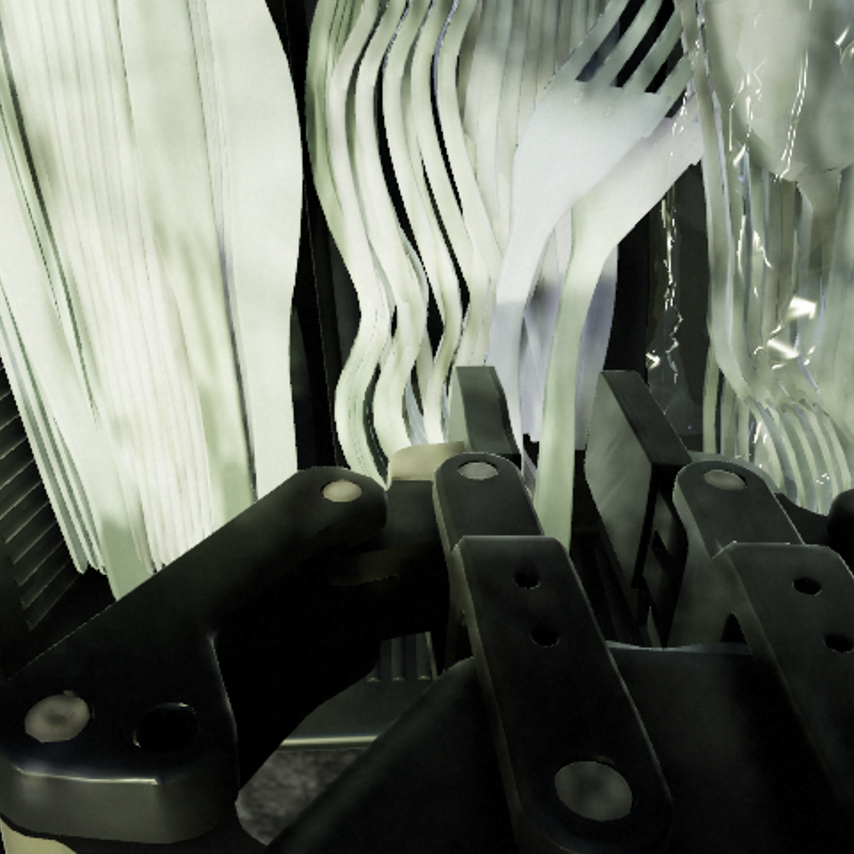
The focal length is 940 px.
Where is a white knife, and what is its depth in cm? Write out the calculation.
Location: (253, 157)
Opposite edges: (231, 250), (298, 243)
Size in pixels = √((298 - 231)² + (250 - 243)²) = 67 px
Actual size ≈ 1.5 cm
Depth = focal length · actual size / size in pixels = 940 · 1.5 / 67 = 21.0 cm
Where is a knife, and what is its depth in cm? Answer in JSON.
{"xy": [173, 221], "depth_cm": 21.2}
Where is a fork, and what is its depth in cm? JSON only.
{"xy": [604, 127], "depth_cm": 19.7}
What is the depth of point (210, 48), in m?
0.195
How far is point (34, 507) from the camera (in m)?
0.253
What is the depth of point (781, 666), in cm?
8.6
